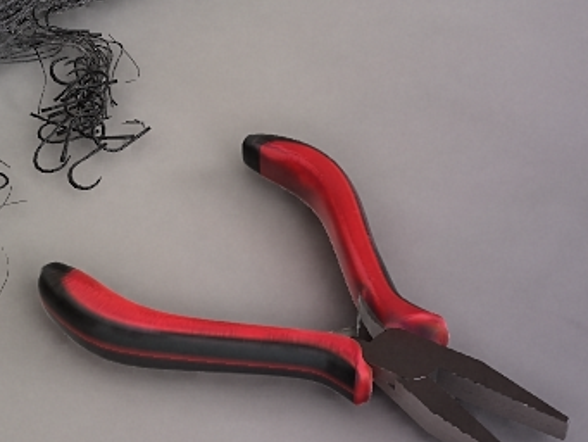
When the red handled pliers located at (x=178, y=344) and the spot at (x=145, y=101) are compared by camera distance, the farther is the spot at (x=145, y=101).
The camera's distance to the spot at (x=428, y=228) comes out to 29.0 cm.
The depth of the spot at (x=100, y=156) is 32.0 cm.
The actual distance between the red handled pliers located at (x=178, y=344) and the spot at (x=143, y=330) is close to 0.8 cm.
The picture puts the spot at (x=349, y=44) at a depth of 36.2 cm.
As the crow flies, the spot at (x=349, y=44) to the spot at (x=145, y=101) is 6.9 cm.
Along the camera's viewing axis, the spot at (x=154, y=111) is 33.6 cm out.
